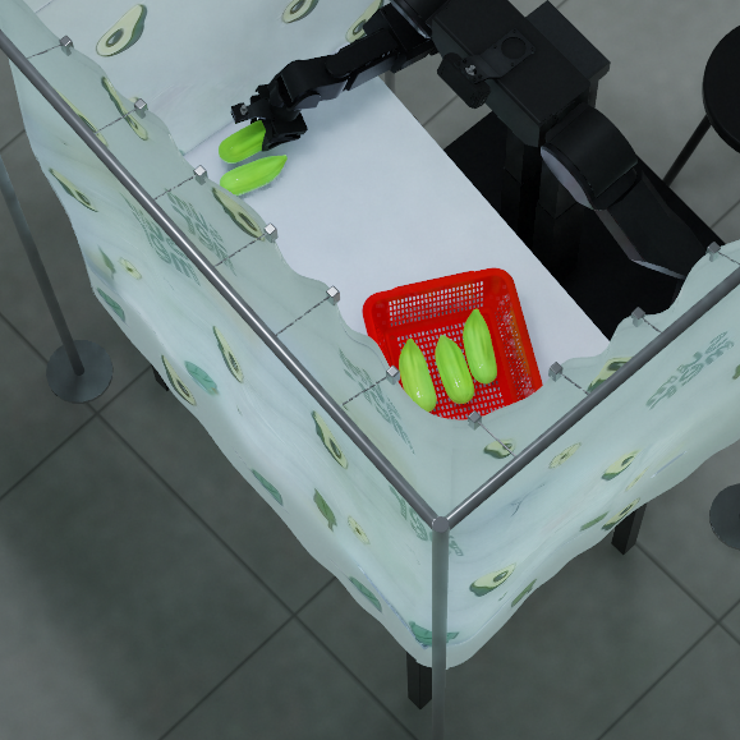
How far is the point at (x=681, y=88) beyond the green elongated vegetable located at (x=243, y=150) as seen from the camera? 0.93 m
What's farther from the viewpoint: the point at (x=107, y=156) or the point at (x=389, y=326)? the point at (x=389, y=326)
Need depth of the point at (x=736, y=617) from the camera. 4.75 m
Next: the point at (x=362, y=361) or the point at (x=426, y=367), which is closer to the camera? the point at (x=362, y=361)
